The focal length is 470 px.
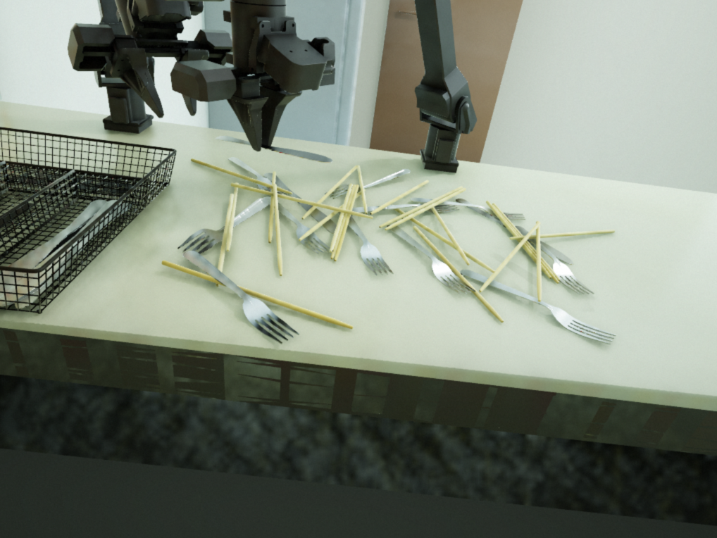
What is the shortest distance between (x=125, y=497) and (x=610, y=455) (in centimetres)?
55.5

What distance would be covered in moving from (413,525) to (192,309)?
336 millimetres

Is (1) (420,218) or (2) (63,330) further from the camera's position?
(1) (420,218)

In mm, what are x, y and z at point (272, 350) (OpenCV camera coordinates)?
(-73, 69, 405)

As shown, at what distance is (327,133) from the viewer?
2.162 metres

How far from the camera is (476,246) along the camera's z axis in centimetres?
61.9

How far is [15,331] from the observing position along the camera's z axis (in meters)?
0.463

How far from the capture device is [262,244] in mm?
556

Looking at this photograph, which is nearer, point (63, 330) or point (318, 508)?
point (63, 330)

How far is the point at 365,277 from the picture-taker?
522mm

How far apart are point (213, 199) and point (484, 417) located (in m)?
0.438

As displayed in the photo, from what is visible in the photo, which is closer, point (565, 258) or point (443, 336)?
point (443, 336)

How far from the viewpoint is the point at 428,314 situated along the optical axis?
0.478 m

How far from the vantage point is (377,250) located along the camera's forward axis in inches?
22.29

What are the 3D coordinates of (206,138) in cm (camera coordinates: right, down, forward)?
(-27.2, -23.5, 85.2)

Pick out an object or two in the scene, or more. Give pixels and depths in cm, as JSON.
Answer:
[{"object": "silver knife", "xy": [295, 152], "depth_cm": 53.7}, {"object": "silver fork", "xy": [441, 271], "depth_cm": 54.6}, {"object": "yellow chopstick", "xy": [322, 318], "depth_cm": 44.4}]

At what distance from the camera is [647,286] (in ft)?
1.919

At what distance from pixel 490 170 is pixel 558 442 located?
51.4 cm
